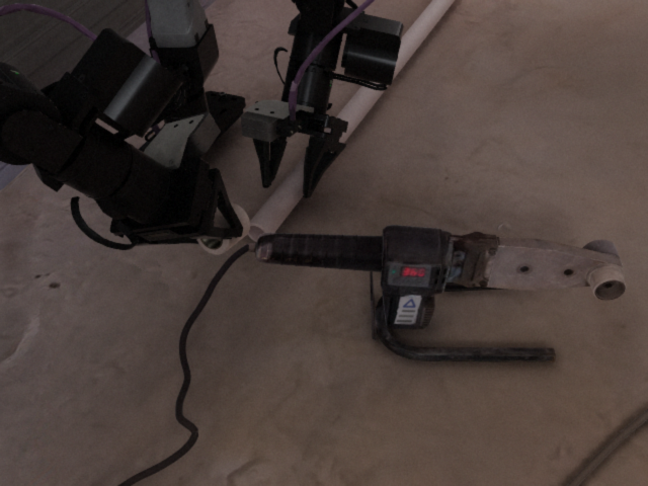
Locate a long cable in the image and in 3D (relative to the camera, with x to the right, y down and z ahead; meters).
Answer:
(640, 420), at (0.278, 0.156, 0.602)

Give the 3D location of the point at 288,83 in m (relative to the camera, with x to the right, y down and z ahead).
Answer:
(-0.043, -0.190, 0.817)

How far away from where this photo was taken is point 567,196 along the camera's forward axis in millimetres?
841

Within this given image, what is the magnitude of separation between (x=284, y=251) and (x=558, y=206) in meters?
0.380

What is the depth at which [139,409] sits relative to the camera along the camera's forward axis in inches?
25.93

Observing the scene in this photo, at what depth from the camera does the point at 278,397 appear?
25.86 inches

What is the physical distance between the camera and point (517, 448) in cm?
59.9

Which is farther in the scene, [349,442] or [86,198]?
[86,198]

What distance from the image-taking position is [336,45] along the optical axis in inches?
31.96

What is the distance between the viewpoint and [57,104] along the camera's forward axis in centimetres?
54.1

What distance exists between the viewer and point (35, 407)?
669mm

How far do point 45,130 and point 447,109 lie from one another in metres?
0.647

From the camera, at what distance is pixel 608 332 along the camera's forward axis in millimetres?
684

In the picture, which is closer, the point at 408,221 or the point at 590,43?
the point at 408,221

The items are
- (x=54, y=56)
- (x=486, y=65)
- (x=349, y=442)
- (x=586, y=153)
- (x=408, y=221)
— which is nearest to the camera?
(x=349, y=442)

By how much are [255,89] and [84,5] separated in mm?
594

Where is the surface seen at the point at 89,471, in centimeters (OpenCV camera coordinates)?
(-21.0, 20.5, 61.4)

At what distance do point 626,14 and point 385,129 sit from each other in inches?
21.00
